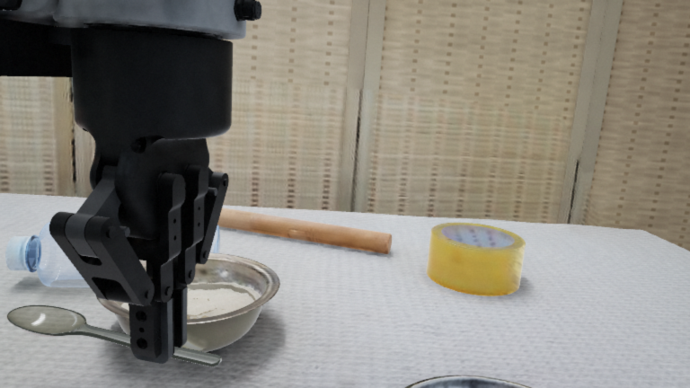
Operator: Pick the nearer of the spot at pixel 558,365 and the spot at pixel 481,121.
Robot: spot at pixel 558,365
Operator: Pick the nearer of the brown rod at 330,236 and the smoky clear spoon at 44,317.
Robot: smoky clear spoon
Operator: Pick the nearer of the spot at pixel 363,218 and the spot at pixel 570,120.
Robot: spot at pixel 363,218
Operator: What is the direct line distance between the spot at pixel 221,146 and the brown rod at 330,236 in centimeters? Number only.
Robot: 36.8
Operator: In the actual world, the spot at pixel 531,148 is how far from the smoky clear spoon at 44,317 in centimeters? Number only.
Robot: 91.0
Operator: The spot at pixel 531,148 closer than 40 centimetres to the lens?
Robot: no
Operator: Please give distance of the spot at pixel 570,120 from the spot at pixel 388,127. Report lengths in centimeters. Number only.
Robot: 37.6
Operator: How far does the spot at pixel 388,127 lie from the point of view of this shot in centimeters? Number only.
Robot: 95.1
